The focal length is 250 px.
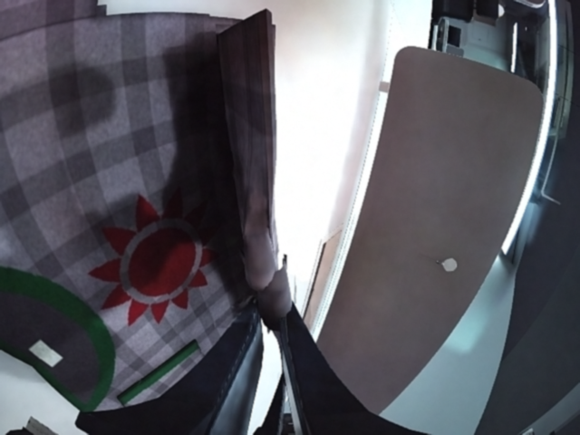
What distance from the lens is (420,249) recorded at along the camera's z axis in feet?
1.57

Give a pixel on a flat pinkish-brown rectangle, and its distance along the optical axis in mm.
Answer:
(320,278), 531 mm

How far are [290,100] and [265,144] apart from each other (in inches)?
6.77

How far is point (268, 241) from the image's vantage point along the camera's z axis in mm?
90

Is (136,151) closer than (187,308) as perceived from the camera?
Yes

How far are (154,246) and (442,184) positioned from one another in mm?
484

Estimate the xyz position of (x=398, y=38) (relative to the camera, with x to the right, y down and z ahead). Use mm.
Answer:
(266, -439, 465)

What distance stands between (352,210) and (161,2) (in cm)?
52.8

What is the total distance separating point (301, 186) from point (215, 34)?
0.21 metres

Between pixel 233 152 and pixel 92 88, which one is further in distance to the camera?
pixel 233 152

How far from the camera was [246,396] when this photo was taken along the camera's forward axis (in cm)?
7.0

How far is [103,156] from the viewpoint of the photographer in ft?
0.33

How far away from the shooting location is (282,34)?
17.7 centimetres

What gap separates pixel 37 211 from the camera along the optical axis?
7.6cm

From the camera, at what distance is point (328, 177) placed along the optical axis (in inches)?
14.66

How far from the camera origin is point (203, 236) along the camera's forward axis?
18.7 cm

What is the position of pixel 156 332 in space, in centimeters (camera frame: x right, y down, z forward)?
(-10.9, 9.4, 17.0)

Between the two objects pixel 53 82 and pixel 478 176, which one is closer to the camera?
pixel 53 82
